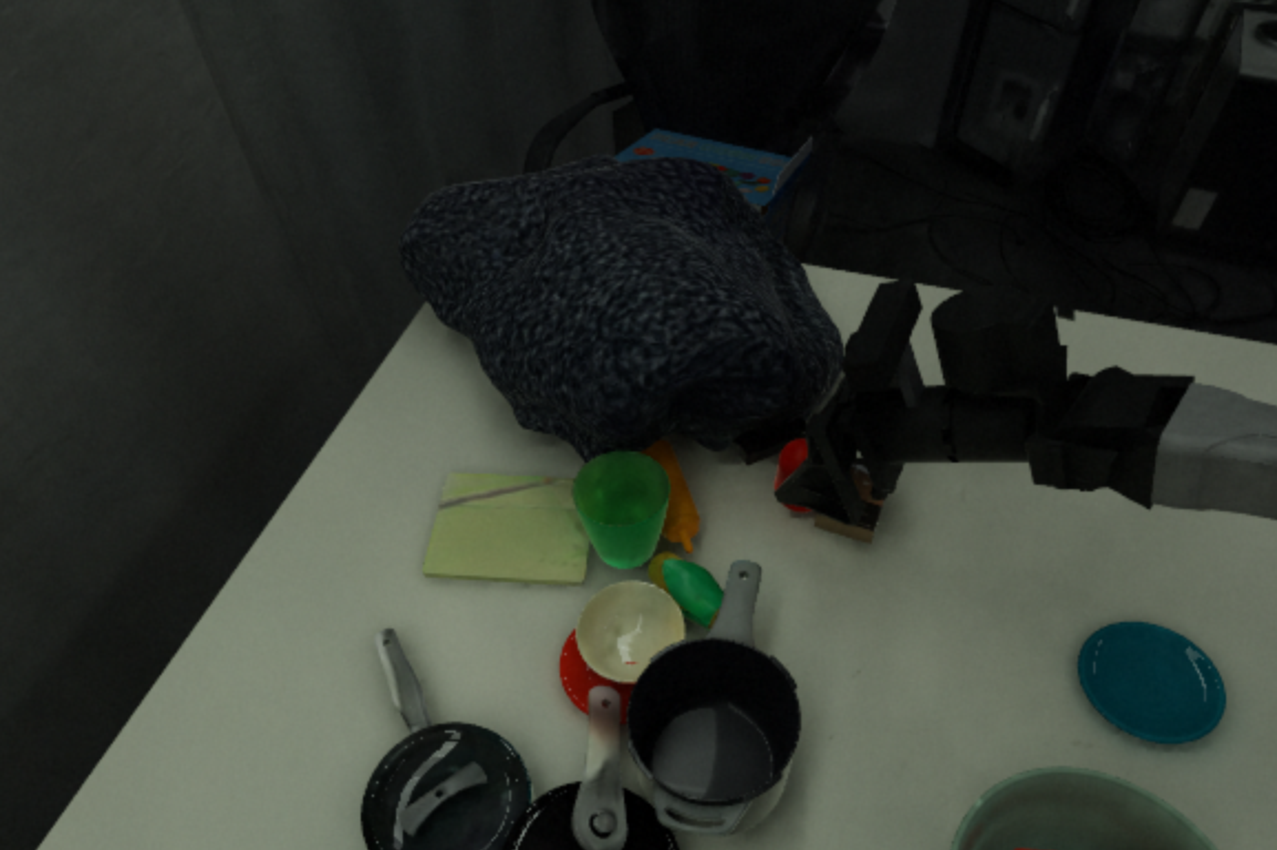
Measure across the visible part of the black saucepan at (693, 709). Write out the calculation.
Physical size ≈ 11.7 cm
Edges: (626, 730), (794, 679)
Apparent size = √((794 - 626)² + (730 - 679)²) = 176 px
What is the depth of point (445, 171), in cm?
158.7
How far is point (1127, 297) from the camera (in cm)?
207.7
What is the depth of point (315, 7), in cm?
107.6
